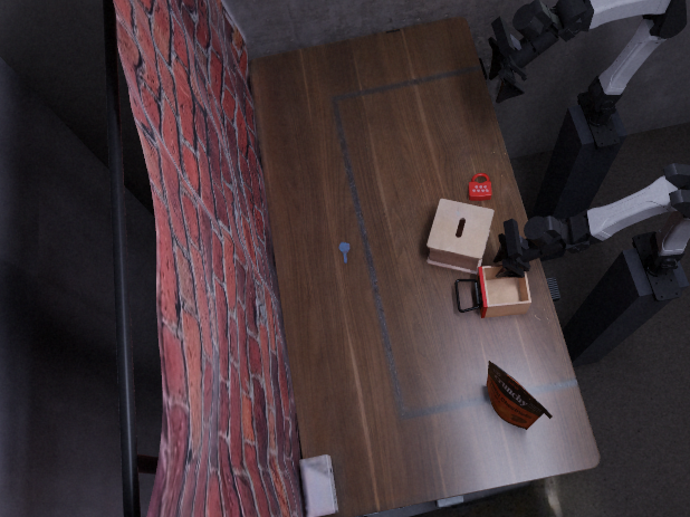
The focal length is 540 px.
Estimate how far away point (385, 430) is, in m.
1.392
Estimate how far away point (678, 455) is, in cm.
215.4
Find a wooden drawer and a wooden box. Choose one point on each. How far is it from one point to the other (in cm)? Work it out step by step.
Wooden drawer: pixel (494, 300), depth ≈ 148.1 cm
Wooden box: pixel (461, 245), depth ≈ 142.0 cm
Gap in the image plane ≈ 17.3 cm
Depth gap = 148.1 − 142.0 = 6.1 cm
Distance = √(gap in the image plane² + depth gap²) = √(17.3² + 6.1²) = 18.3 cm
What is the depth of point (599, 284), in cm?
172.8
